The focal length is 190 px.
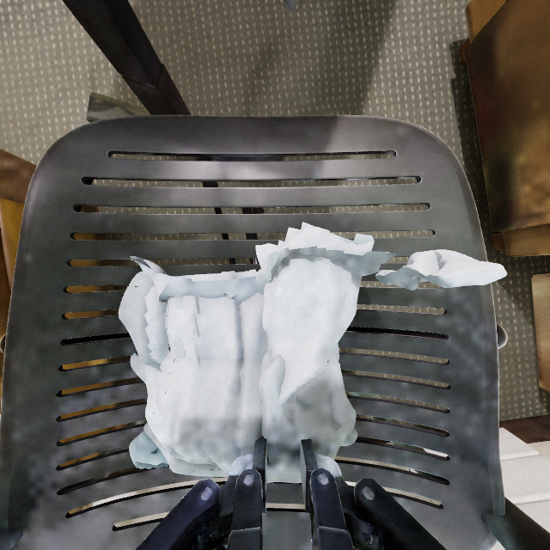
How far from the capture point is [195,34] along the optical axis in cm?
63.5

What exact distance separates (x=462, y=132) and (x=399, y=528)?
1023 mm

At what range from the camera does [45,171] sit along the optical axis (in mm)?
168

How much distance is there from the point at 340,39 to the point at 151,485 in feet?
3.87

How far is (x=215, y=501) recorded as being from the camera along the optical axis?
80mm

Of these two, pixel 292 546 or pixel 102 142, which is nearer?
pixel 102 142

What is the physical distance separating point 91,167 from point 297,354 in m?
0.24

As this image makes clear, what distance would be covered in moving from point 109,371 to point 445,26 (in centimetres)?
129.7

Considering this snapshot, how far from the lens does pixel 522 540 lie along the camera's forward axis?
0.16 m

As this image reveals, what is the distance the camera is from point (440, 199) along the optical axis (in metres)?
0.17

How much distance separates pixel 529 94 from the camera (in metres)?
0.46

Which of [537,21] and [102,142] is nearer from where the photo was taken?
[102,142]

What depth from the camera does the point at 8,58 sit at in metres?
0.63

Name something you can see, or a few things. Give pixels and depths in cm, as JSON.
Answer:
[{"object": "black chair", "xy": [79, 161], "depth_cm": 17.3}, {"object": "crumpled pale grey cloth", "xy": [216, 371], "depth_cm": 14.1}]

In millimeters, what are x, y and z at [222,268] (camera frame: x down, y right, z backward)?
(-7, -57, -203)

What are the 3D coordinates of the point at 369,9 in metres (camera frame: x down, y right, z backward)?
(-0.906, 0.323, -0.640)

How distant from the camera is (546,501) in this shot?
35.6 cm

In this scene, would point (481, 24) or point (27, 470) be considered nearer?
point (27, 470)
